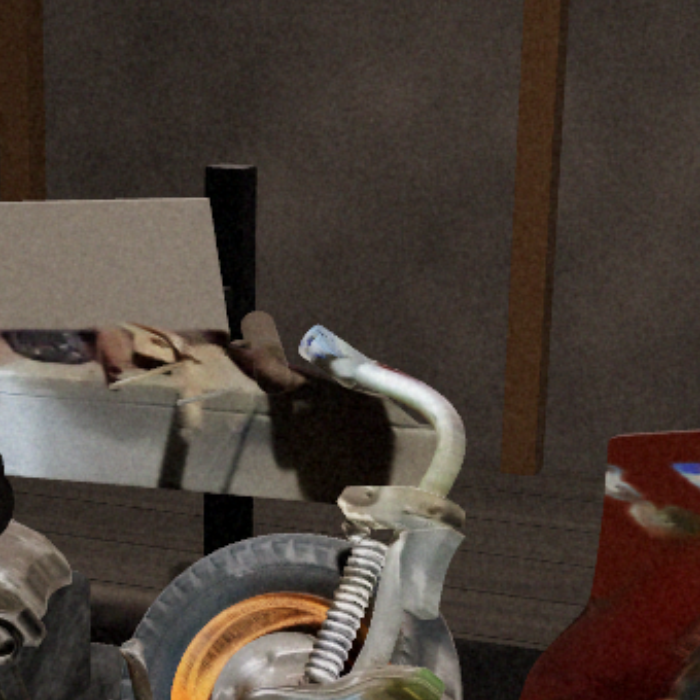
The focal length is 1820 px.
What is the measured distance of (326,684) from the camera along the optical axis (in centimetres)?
185.6

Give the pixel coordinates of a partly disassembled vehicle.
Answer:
[252, 643]

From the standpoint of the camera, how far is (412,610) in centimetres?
186.1

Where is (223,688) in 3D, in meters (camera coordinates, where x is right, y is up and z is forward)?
(-0.135, -0.361, 1.929)

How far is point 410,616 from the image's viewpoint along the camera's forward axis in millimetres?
1912

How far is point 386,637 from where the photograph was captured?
6.121ft

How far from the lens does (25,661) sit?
197.3 centimetres

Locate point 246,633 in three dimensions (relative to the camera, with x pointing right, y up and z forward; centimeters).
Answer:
(-11.3, -30.8, 197.2)

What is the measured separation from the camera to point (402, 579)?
1.870 m

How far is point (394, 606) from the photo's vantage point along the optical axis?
1872 mm

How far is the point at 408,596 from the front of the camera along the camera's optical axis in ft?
6.116
